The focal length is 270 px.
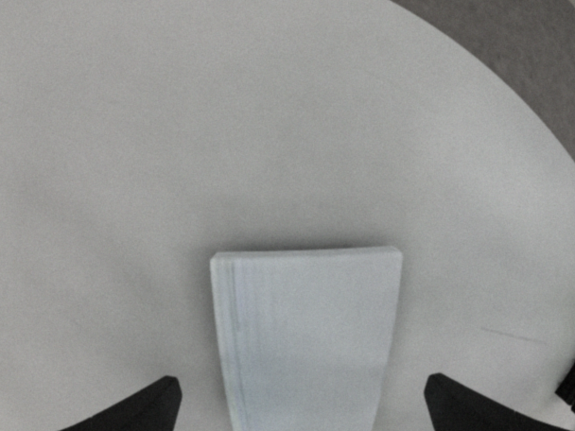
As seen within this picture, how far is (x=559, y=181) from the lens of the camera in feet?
0.303

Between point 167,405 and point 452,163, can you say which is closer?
point 167,405

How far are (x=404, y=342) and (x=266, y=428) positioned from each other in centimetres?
7.0

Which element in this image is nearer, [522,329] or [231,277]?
[231,277]

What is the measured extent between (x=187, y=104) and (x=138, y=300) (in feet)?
0.270

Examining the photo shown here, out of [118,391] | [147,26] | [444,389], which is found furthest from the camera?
[118,391]

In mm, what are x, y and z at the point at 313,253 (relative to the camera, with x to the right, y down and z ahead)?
(8, 11, 80)

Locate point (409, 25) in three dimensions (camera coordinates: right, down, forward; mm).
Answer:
(50, -78, 84)

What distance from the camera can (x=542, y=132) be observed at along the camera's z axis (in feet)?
0.293

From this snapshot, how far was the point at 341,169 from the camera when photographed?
93 mm

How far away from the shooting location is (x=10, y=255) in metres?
0.099

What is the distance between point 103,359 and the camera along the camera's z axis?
106mm

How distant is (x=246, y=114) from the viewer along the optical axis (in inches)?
3.55

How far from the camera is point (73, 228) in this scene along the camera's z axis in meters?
0.096

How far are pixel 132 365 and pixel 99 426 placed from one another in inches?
2.93

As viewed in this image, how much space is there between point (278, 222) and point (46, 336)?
15.9cm

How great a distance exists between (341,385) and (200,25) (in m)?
0.148

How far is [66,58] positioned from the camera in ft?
0.278

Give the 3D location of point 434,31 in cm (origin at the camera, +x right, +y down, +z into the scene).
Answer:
(6.2, -7.8, 8.4)

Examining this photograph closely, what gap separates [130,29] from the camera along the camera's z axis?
84mm

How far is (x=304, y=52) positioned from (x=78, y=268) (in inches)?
5.32

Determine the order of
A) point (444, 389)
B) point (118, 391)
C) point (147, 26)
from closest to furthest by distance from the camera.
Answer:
point (444, 389), point (147, 26), point (118, 391)
